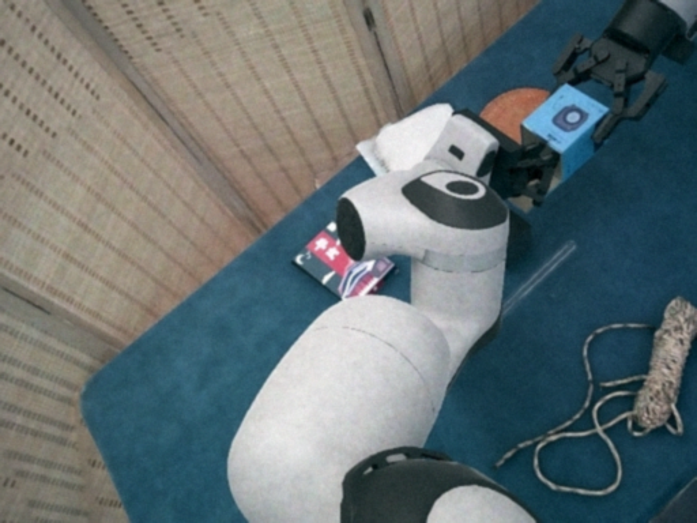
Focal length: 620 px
Give me the range from the camera to the glass test tube near [527, 289]. Use centimeters.
Answer:
88.8 cm
How far off is pixel [45, 71] from whoever took this picture in centimeters?
Answer:
103.8 cm
Let me check the distance from the glass test tube near [527, 289] to pixel [670, 207]. Use centimeters.
Answer:
24.4 cm
Camera distance of pixel [670, 207] in centimeters?
Answer:
90.1 cm
Farther one, pixel [279, 371] or pixel [279, 180]?
Answer:
Pixel [279, 180]
Which is nearer to us in this shot, pixel [134, 313] or pixel [149, 368]?
Answer:
Pixel [149, 368]
Let me know the depth of pixel [108, 505]. Use centimeters.
Answer:
120.7 cm
